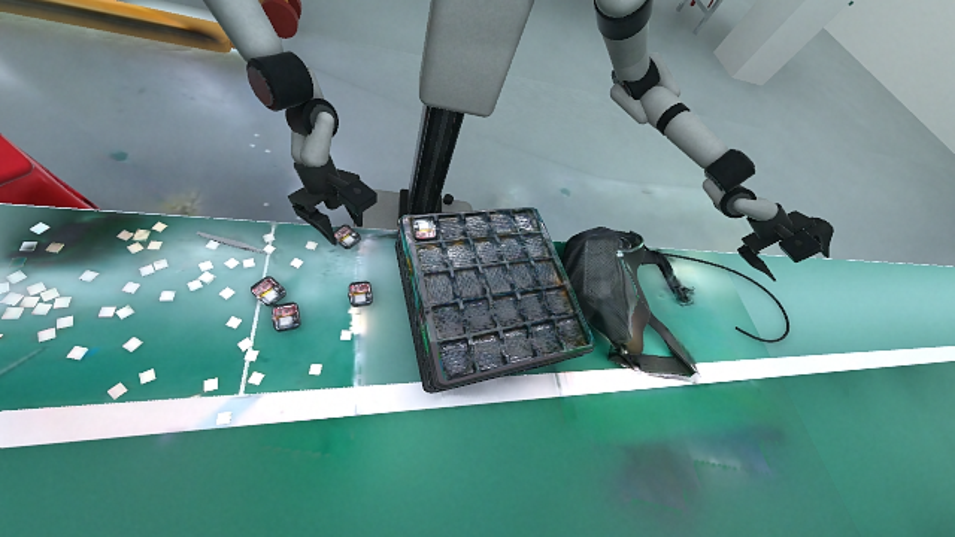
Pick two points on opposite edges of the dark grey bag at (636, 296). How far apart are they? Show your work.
True span: about 32.5 cm
Edges: (608, 228), (670, 374)
Span in the image = sqrt((670 - 608)^2 + (374 - 228)^2) = 159 px
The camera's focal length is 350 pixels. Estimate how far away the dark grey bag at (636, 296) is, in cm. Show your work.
Depth = focal length * true span / span in the image = 350 * 32.5 / 159 = 71.5 cm
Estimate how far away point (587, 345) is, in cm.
56.0
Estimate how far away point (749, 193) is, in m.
0.647
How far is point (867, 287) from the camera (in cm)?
107.8
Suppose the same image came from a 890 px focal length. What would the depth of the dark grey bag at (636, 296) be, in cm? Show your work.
Depth = focal length * true span / span in the image = 890 * 32.5 / 159 = 181.9 cm
